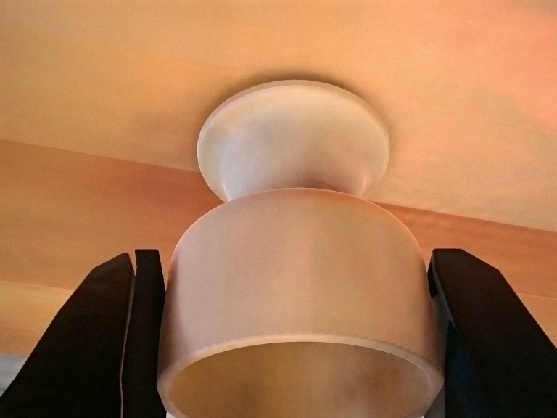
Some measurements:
> Give me the range from the camera to the surface at (258, 234).
About 8.3 centimeters.
> Range to the surface at (121, 260)?
About 9.2 centimeters.
> how far is it the surface at (426, 46) to the surface at (325, 405)
About 7.3 centimeters.
> Between the surface at (250, 191) and the surface at (258, 234), what's the distance?
About 2.6 centimeters.
> Estimate the distance between the camera and the surface at (325, 405).
About 10.9 centimeters.
> Can you tell how far the surface at (266, 290) is from the camera?
About 7.7 centimeters.
> I need the actual distance from the surface at (121, 260) to the surface at (257, 77), not the on-screen one.
About 4.7 centimeters.
> distance camera the surface at (426, 46)
About 10.8 centimeters.
